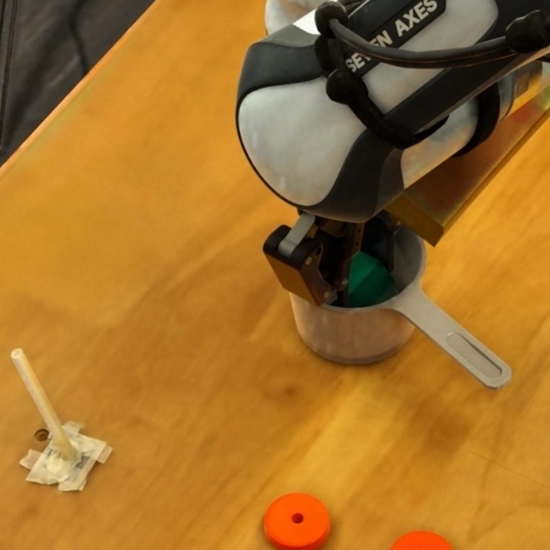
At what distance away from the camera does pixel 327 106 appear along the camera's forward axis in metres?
1.017

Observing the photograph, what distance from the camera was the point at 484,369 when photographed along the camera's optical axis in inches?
50.72

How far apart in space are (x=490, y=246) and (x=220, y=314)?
0.177 metres

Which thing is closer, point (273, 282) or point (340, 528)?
point (340, 528)

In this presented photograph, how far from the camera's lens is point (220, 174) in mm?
1472

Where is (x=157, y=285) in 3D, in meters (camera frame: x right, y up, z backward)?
(-0.074, -0.006, -1.413)

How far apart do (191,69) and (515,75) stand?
0.496 m

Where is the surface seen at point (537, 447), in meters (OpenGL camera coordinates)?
(0.154, -0.101, -1.317)

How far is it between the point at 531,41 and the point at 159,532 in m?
0.545

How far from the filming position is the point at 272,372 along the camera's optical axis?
1363 millimetres

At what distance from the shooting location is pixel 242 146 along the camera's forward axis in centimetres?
108.2

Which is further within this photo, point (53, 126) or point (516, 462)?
point (53, 126)

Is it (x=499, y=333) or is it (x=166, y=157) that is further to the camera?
(x=166, y=157)

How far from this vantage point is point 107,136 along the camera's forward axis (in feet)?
4.923

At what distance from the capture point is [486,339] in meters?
1.371

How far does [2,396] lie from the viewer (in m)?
1.363

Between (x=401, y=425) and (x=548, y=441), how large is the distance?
8.7 centimetres
